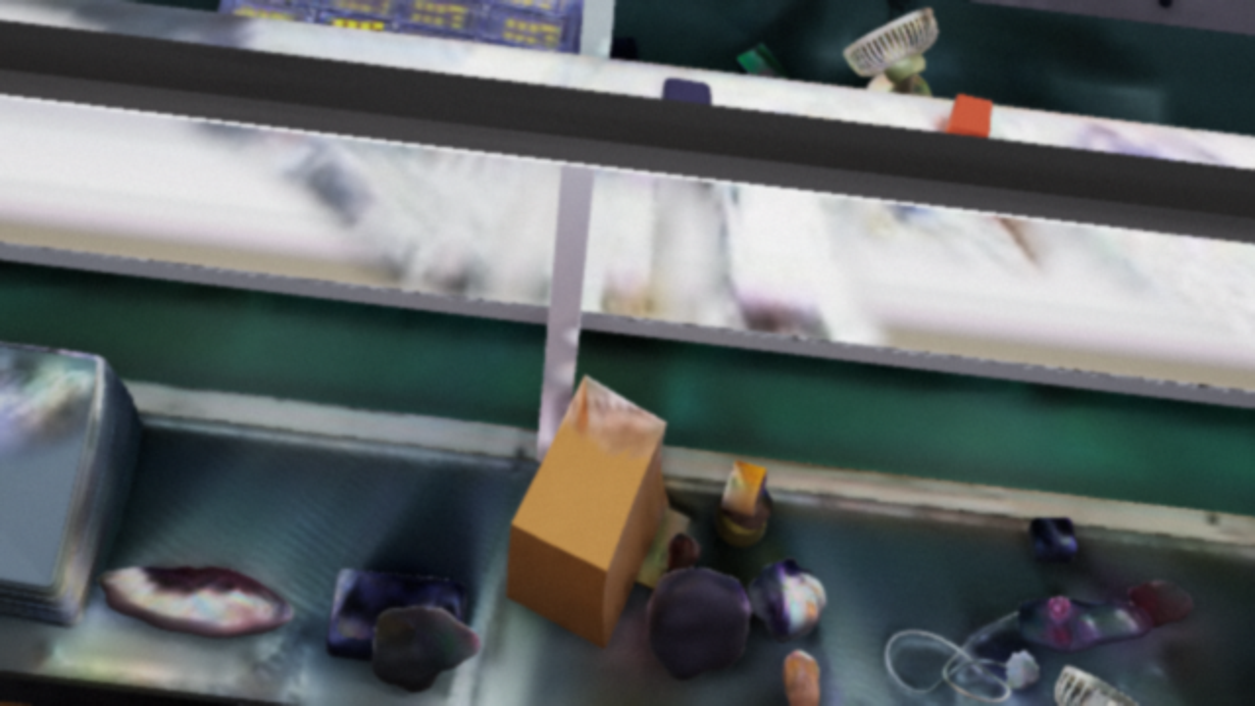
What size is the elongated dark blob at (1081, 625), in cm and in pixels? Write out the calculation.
Real span ≈ 18.8 cm
Endpoints: (1019, 625), (1152, 625)
Apparent span = 1152 − 1019 = 133 px
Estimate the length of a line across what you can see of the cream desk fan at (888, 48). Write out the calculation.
Real span ≈ 11.0 cm
Endpoints: (851, 45), (923, 52)
Apparent span = √((923 − 851)² + (52 − 45)²) = 72 px
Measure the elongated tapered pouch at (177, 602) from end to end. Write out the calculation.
Real span ≈ 24.8 cm
Endpoints: (105, 602), (285, 602)
Apparent span = 285 − 105 = 180 px
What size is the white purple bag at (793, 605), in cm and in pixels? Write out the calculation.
Real span ≈ 10.9 cm
Endpoints: (763, 568), (813, 629)
Apparent span = √((813 − 763)² + (629 − 568)²) = 79 px
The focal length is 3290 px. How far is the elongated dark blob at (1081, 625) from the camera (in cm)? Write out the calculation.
Distance = focal length × real span ÷ apparent span = 3290 × 18.8 ÷ 133 = 465.1 cm
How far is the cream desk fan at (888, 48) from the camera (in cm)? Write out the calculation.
Distance = focal length × real span ÷ apparent span = 3290 × 11.0 ÷ 72 = 502.6 cm
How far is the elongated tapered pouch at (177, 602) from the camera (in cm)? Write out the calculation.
Distance = focal length × real span ÷ apparent span = 3290 × 24.8 ÷ 180 = 453.3 cm
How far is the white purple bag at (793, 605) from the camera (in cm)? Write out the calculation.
Distance = focal length × real span ÷ apparent span = 3290 × 10.9 ÷ 79 = 453.9 cm
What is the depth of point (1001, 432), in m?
4.788
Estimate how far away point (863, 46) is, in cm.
492.0
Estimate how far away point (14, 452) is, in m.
4.484
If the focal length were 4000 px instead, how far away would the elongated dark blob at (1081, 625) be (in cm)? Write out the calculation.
Distance = focal length × real span ÷ apparent span = 4000 × 18.8 ÷ 133 = 565.4 cm
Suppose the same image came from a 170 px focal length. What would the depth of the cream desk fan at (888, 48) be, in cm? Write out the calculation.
Distance = focal length × real span ÷ apparent span = 170 × 11.0 ÷ 72 = 26.0 cm
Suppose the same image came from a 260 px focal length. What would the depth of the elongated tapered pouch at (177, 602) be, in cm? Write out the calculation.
Distance = focal length × real span ÷ apparent span = 260 × 24.8 ÷ 180 = 35.8 cm
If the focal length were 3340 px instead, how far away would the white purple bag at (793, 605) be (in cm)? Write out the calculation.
Distance = focal length × real span ÷ apparent span = 3340 × 10.9 ÷ 79 = 460.8 cm
